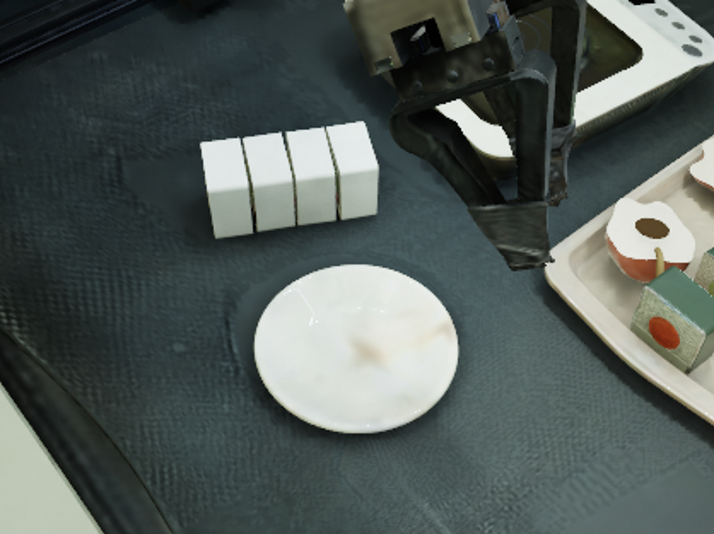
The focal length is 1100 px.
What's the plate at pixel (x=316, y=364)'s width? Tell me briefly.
The true width of the plate at pixel (x=316, y=364) is 99 millimeters.

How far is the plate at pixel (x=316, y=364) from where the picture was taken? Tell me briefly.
From the viewpoint of this photo, the plate at pixel (x=316, y=364) is 541 millimeters away.

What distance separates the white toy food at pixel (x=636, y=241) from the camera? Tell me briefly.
Along the camera's viewing axis, the white toy food at pixel (x=636, y=241) is 555 millimeters out.

